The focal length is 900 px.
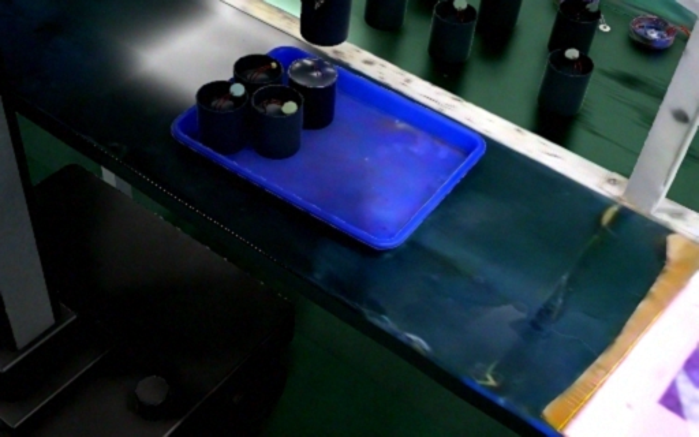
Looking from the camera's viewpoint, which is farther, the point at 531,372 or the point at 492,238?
the point at 492,238

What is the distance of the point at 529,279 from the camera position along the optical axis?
100.9 centimetres

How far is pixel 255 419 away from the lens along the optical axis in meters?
1.655

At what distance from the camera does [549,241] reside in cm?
105.4

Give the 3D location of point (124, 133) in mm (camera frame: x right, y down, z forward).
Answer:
(-281, -107, 1127)

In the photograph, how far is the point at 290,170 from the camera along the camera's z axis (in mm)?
1099

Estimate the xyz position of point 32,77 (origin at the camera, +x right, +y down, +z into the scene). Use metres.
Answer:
(-0.420, -0.187, 1.190)

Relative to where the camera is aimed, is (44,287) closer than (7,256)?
No

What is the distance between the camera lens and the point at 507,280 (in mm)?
1005

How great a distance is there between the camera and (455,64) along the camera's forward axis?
129.6 centimetres

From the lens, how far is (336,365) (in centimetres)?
182.8

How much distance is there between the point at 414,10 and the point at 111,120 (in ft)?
1.681

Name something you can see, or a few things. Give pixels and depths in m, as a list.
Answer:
- black cylinder (456, 34): 1.256 m
- post (668, 152): 1.038 m
- blue tray (370, 135): 1.157 m

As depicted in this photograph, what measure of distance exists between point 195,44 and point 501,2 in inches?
17.78

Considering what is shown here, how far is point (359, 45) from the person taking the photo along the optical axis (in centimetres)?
131.0

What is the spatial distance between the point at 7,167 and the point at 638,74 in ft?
2.901

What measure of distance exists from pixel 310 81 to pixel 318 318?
2.898 feet

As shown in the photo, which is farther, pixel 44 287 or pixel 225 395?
pixel 225 395
